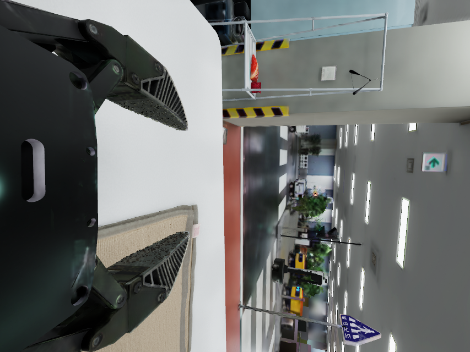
Pixel (184,319) — how far ahead of the fingertips along the approach axis? Round it.
In the pointing direction, the distance still to close between the jaws and pixel (184,319) is 0.21m.
For alignment with pixel (184,319), would you move the gripper left or right?
Aligning the TCP with pixel (184,319) requires a shift to the left.
What lateral correction lines the TCP up with pixel (158,313)? Round it.
Laterally, pixel (158,313) lies away from the gripper tips by 0.13m to the left.
Please say distance from gripper finger tip until pixel (195,303). Round it.
Measured from the fingertips, pixel (195,303) is 0.41m away.
What advance is still needed to bring the fingertips level with pixel (158,313)? Round it.
Only counting the approach direction, pixel (158,313) is forward of the fingertip plane by 0.13m.
Should the arm shift up or down, in the image from its camera, to be aimed at pixel (184,319)?
The gripper, to aim squarely at pixel (184,319), must move in the image down.
In the wrist-mounted camera's picture, how far above or below the tool's aim does pixel (158,313) appear? Round it.
On the wrist cam picture, pixel (158,313) is away from where the fingers aim, vertically, by 0.23m down.
